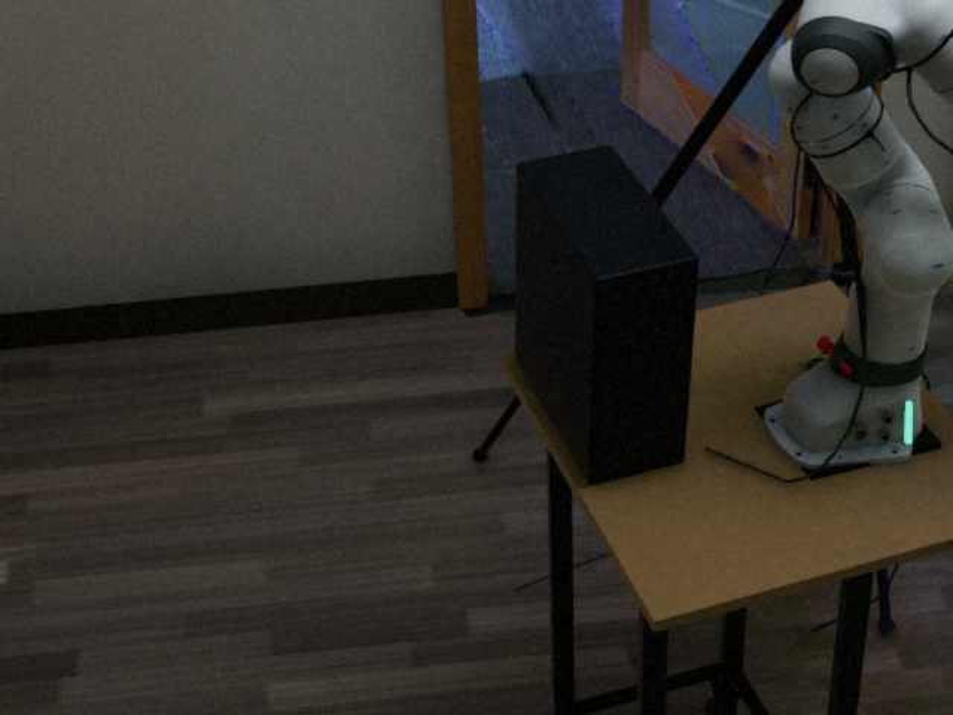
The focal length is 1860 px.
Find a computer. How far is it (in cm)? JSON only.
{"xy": [602, 358], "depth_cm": 239.9}
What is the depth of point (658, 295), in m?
2.373
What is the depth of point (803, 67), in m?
2.176
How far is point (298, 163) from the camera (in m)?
4.025
